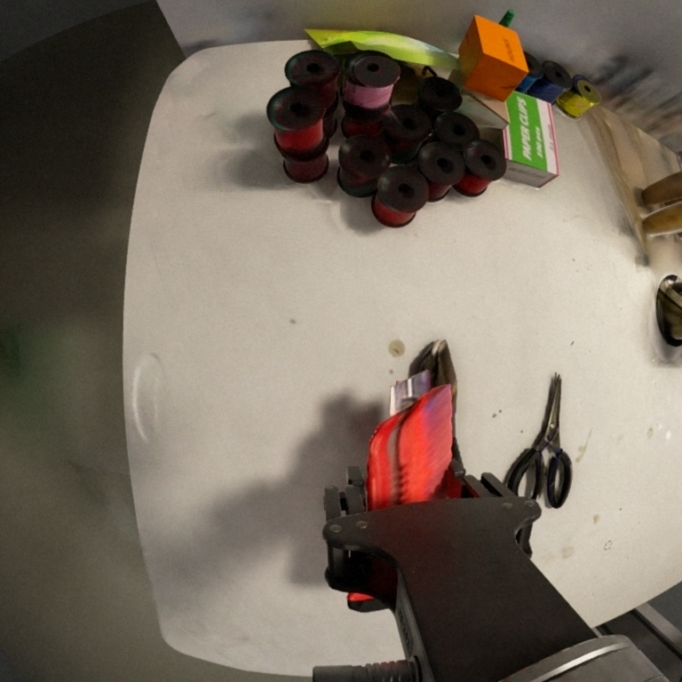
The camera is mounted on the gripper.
Which way is the long yellow-green packet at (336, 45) from the hand, and how far along each of the hand's axes (inches)? Round it. Say it as you would aloud. -> left: one inch, up: eleven inches and forward: one inch
